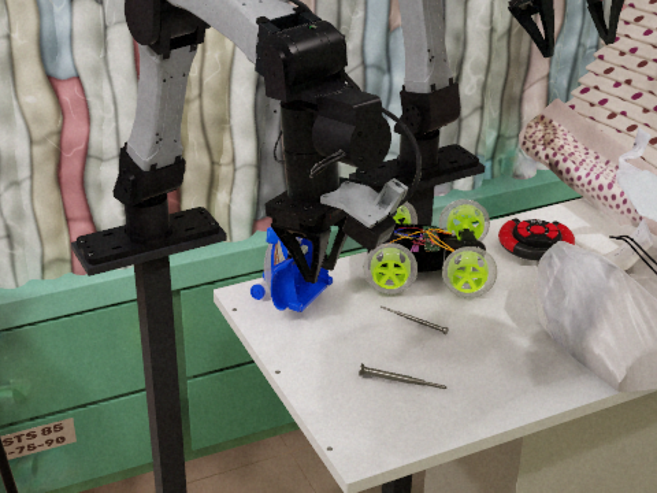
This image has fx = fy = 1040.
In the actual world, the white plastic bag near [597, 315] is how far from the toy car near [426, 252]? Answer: 0.8 feet
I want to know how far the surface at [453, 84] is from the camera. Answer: 5.2 feet
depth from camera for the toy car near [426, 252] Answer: 4.5 feet
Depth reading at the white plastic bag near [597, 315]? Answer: 4.1 feet
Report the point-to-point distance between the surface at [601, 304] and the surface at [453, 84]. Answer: 1.6 feet
